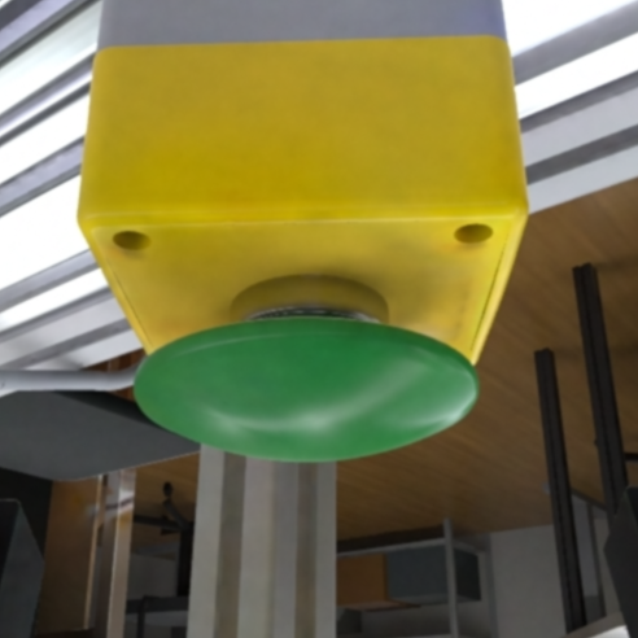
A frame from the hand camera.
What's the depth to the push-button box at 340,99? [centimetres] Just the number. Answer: 14.2
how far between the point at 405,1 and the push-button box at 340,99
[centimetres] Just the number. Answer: 2.3
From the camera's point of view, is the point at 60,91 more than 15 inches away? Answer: No.
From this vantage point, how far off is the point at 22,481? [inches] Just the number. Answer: 64.8
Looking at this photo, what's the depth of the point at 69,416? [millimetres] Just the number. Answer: 1360
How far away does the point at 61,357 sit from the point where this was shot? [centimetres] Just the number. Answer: 36.1
